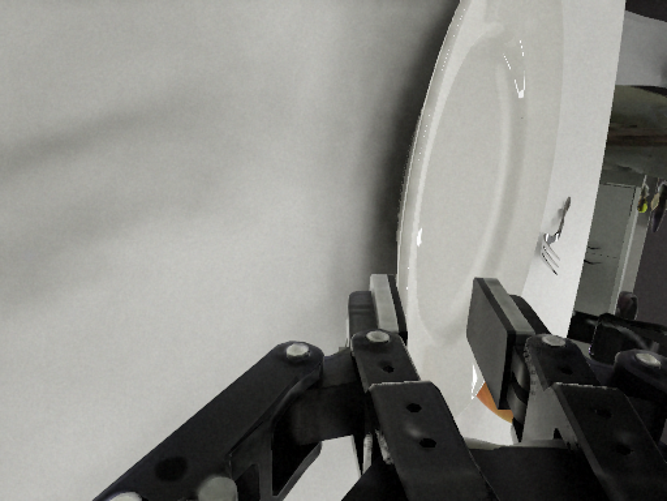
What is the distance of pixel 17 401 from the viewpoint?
0.111 metres

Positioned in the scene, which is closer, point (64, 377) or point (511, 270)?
point (64, 377)

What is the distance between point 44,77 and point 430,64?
0.617 ft

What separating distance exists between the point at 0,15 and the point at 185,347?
9.0 cm

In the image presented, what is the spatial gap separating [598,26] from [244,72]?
63.4 centimetres

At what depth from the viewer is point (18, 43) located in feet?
0.320

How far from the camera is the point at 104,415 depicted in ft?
0.431

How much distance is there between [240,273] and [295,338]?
46 mm

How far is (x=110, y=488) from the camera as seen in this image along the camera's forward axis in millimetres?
79

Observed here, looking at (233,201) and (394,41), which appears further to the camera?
(394,41)

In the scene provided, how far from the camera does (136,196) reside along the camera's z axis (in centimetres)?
12.6

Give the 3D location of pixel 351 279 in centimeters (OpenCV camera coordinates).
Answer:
(0.7, 1.2, 22.8)

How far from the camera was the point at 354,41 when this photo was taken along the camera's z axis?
0.632ft

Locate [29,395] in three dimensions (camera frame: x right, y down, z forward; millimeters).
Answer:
(-64, 31, 113)

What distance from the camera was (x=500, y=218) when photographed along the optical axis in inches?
14.78

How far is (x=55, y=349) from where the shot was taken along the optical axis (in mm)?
116

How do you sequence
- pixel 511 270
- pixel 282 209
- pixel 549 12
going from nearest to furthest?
pixel 282 209, pixel 549 12, pixel 511 270
